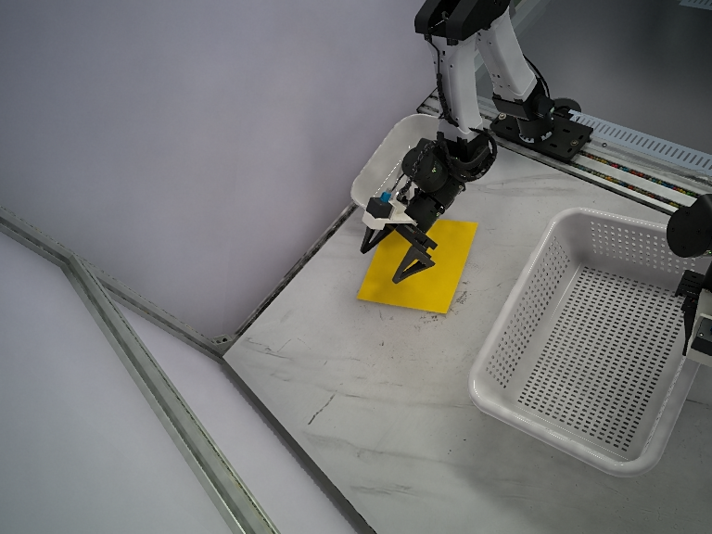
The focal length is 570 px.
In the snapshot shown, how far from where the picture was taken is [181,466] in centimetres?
62.1

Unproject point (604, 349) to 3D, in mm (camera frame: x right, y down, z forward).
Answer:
(386, 127, 885)

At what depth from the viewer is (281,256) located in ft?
4.260

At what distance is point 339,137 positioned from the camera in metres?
1.247

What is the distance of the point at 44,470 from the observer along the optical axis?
0.423 meters

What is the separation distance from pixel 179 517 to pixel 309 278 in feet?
2.446

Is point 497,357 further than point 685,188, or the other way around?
point 685,188

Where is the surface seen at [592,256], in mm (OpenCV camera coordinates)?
(399, -18, 961)

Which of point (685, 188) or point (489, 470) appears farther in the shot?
point (685, 188)

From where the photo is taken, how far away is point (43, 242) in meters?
0.913

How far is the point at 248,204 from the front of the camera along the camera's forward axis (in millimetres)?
1175

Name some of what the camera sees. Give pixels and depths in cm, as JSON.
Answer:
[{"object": "white plastic basket", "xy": [505, 400], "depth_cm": 90.9}]

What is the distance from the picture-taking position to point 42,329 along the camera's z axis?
2.153ft

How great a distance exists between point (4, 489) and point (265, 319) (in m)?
0.858

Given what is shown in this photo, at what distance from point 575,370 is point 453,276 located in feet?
0.930

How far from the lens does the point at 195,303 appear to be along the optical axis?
1204 millimetres

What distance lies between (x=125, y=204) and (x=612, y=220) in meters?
0.810

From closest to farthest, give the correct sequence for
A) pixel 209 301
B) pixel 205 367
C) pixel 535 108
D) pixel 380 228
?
pixel 380 228 < pixel 535 108 < pixel 205 367 < pixel 209 301
